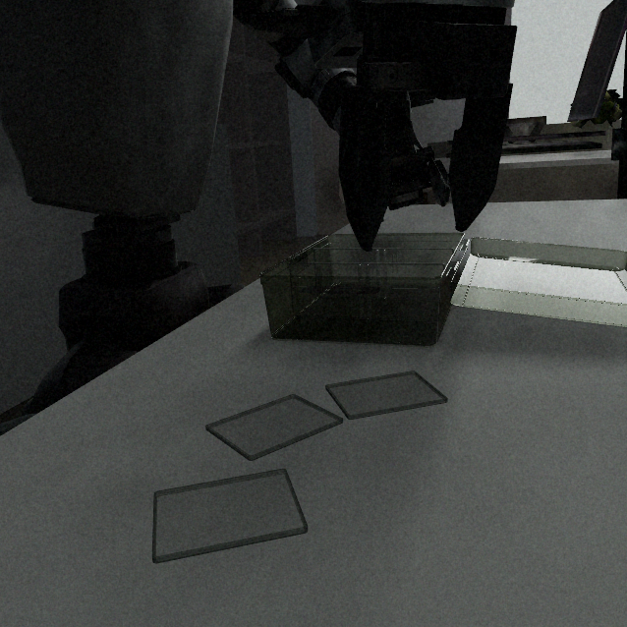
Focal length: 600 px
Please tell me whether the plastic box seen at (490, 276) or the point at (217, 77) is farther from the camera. The point at (217, 77).
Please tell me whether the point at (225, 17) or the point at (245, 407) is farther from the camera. The point at (225, 17).
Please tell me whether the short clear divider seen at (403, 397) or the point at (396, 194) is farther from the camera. The point at (396, 194).
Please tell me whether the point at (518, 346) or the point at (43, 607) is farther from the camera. The point at (518, 346).
